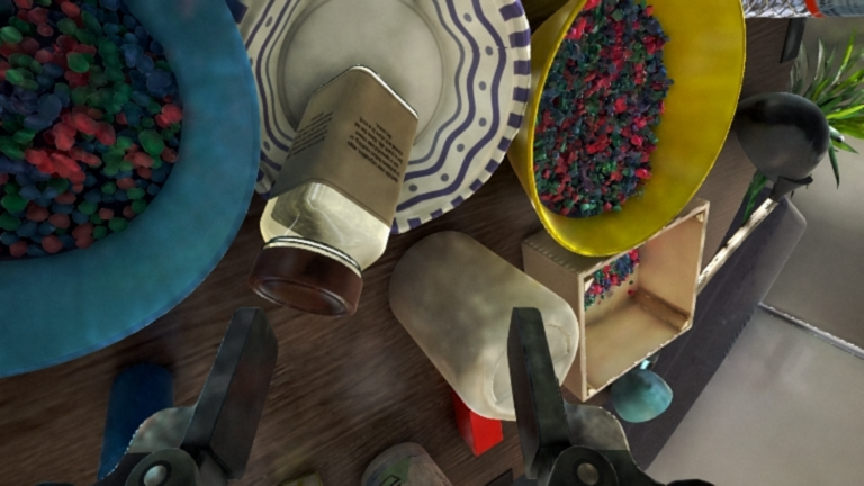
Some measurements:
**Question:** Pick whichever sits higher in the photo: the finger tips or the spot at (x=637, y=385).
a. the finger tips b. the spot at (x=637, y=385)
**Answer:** a

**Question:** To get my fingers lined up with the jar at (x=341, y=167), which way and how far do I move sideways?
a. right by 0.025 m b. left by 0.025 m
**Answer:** b

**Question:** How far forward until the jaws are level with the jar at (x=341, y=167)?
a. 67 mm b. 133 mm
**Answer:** a

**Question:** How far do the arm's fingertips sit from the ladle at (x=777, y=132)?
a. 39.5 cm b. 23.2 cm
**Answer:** a

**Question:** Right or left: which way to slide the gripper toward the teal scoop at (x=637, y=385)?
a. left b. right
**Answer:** b

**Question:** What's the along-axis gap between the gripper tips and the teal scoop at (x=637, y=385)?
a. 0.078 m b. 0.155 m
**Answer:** b

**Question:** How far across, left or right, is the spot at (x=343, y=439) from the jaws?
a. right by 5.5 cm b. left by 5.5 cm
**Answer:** b

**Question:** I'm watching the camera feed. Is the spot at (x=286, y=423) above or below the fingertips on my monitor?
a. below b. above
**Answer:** a

